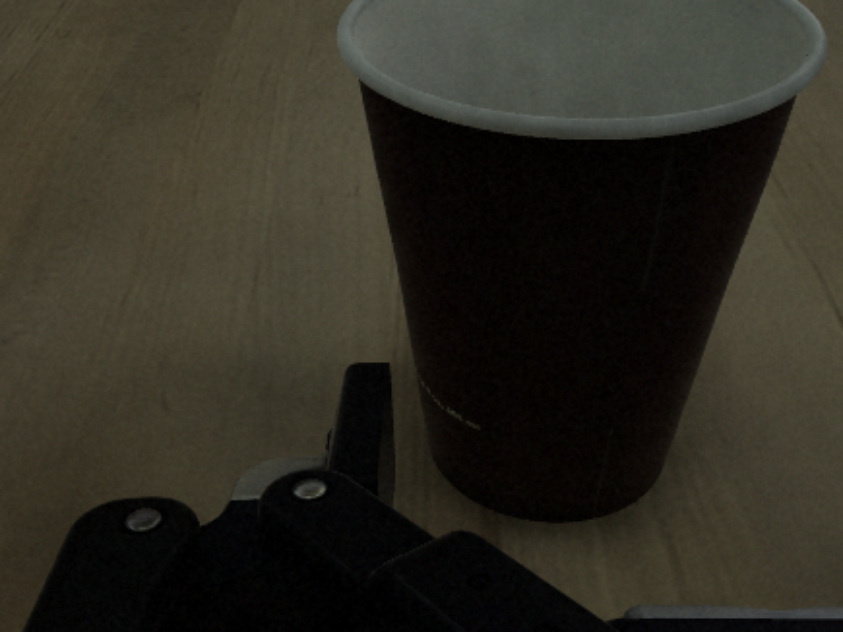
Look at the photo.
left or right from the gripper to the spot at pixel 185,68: left
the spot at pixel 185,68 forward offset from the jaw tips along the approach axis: 28.8cm
